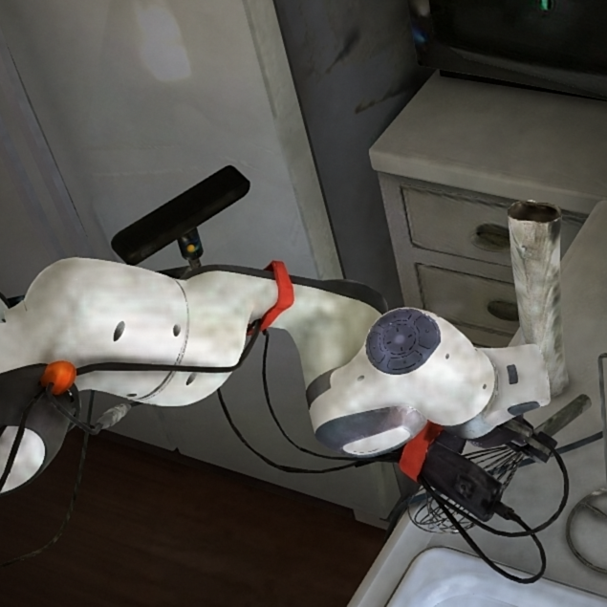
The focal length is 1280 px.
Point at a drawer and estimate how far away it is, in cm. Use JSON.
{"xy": [442, 227], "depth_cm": 212.7}
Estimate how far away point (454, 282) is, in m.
2.21
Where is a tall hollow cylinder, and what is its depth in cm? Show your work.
Location: (527, 225)
Edges: (517, 299), (560, 297)
Span in the image = √((560 − 517)² + (299 − 297)²) = 43 px
Real span ≈ 5.2 cm
Distance from the camera = focal length × real span / span in the image = 1280 × 5.2 / 43 = 154.8 cm
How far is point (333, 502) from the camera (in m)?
2.56
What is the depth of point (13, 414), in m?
0.94
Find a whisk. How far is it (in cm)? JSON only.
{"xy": [560, 418], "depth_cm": 149.9}
